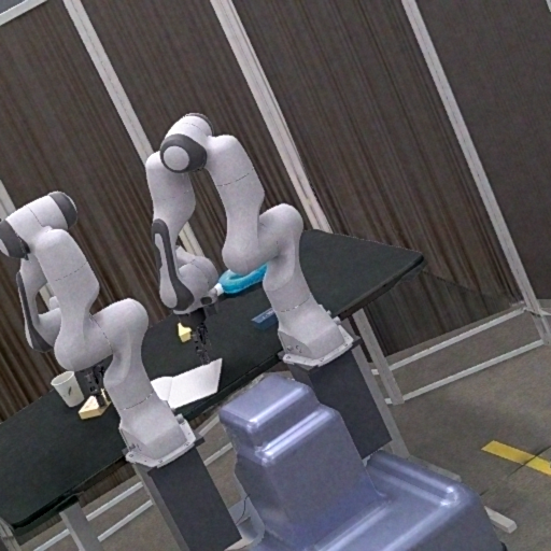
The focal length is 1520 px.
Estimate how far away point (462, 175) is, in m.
4.999
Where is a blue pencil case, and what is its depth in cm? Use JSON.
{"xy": [266, 321], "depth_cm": 438.8}
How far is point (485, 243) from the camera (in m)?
5.086
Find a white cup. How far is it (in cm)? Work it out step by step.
Location: (74, 395)
Edge pixels: (61, 374), (73, 405)
Size in pixels = √((73 - 61)² + (405 - 374)²) = 33 px
Actual size ≈ 10.4 cm
Distance from the camera = focal length × actual size / size in pixels = 1520 × 10.4 / 33 = 479.0 cm
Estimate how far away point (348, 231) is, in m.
5.048
